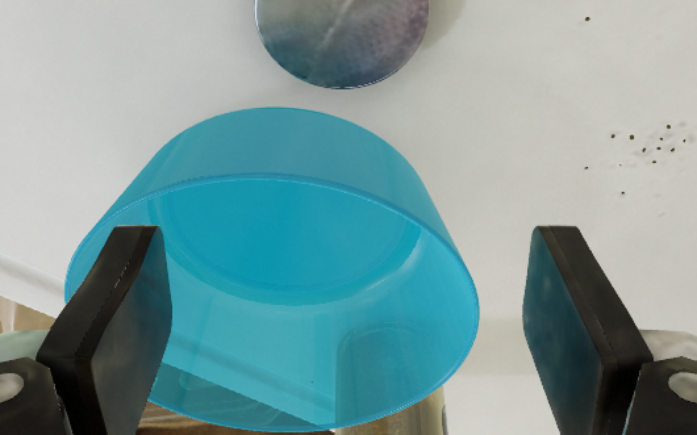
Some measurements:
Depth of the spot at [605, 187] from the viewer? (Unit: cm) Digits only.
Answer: 24.2
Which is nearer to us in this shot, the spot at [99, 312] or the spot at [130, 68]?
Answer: spot at [99, 312]
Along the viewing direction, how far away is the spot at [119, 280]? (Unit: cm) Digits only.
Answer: 10.7
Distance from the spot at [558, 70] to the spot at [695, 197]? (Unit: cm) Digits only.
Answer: 7.5
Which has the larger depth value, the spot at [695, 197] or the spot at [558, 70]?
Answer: spot at [695, 197]
